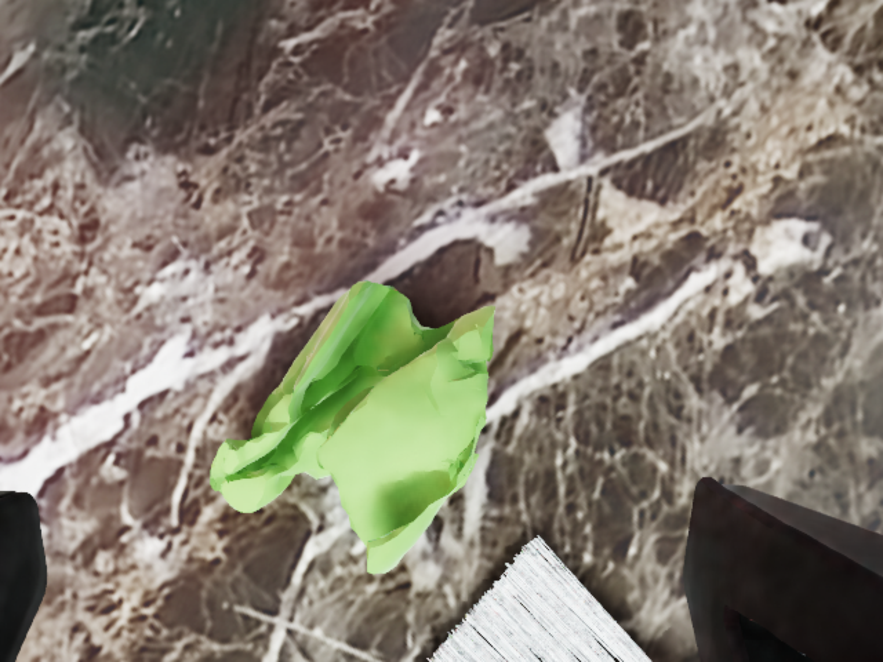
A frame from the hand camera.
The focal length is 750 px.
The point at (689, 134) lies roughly 13.2cm from the fingertips.
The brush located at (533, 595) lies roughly 7.9cm from the fingertips.
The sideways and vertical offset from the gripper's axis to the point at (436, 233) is 1.0cm to the right and 1.8cm up.
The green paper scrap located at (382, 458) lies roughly 4.7cm from the fingertips.
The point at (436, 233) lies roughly 10.2cm from the fingertips.
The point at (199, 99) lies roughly 14.3cm from the fingertips.
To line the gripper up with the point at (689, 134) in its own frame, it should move 7.0cm to the right and 4.1cm up.
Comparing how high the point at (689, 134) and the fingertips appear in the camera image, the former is higher.
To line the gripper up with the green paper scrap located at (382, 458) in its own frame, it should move 0.1cm to the right and 1.3cm down.
